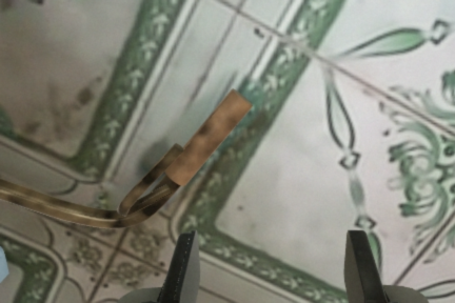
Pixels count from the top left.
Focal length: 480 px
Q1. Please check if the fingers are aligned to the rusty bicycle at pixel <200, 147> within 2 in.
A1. no

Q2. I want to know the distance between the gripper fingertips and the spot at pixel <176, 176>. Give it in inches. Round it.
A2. approx. 12 in

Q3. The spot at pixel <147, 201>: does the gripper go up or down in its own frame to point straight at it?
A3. down

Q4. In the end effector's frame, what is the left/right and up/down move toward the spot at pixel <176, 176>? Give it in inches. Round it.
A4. 4 in left, 4 in down

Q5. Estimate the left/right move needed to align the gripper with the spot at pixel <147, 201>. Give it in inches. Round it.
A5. 4 in left

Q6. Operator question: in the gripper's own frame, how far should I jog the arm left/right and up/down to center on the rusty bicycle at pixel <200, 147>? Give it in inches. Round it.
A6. 3 in left, 3 in down

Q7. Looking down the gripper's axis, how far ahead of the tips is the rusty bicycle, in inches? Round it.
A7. approx. 11 in

